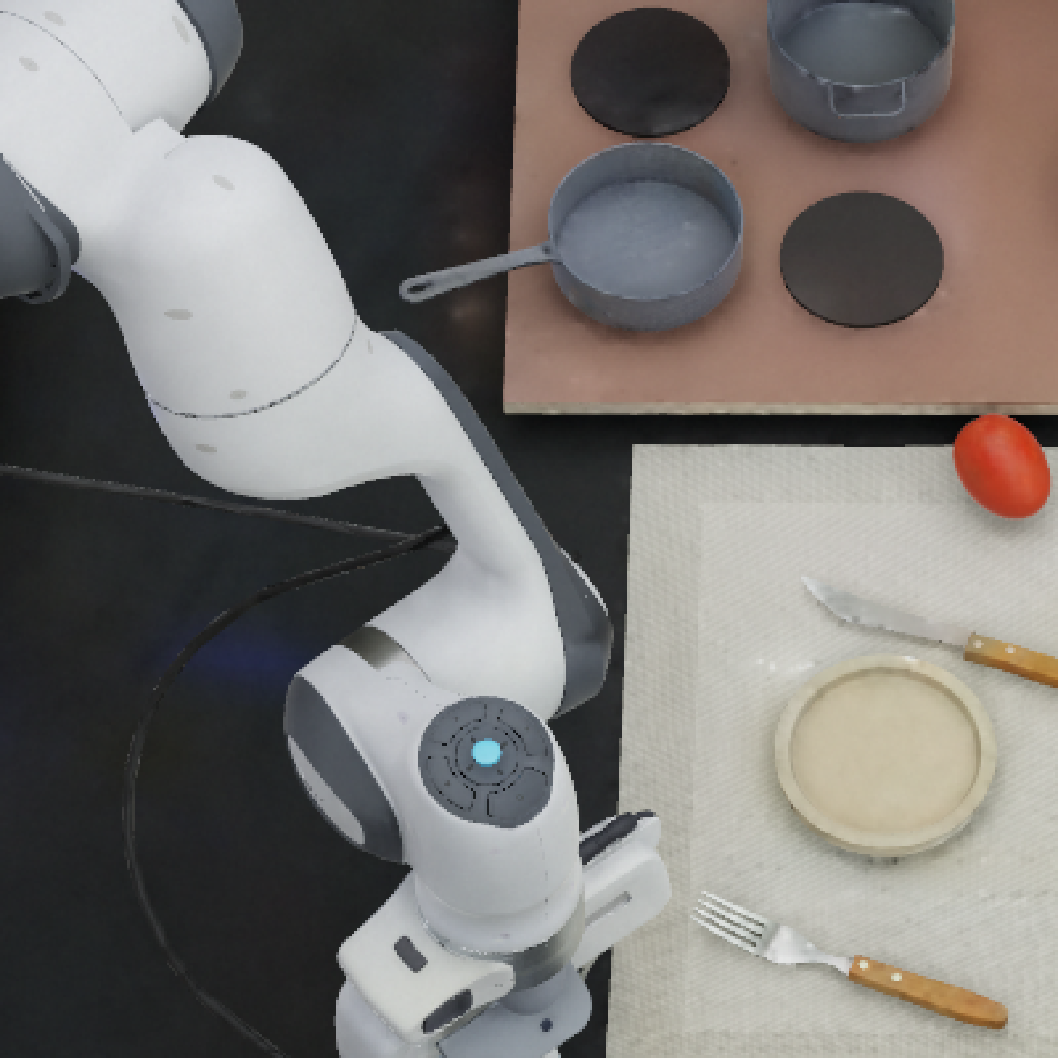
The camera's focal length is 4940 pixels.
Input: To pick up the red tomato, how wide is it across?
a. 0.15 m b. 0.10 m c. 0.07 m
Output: c
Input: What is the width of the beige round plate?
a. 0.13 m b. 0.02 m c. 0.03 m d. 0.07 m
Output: a
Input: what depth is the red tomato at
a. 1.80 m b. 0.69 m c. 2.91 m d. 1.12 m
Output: c
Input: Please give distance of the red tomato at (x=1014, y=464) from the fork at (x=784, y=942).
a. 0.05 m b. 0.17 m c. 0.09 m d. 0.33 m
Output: d
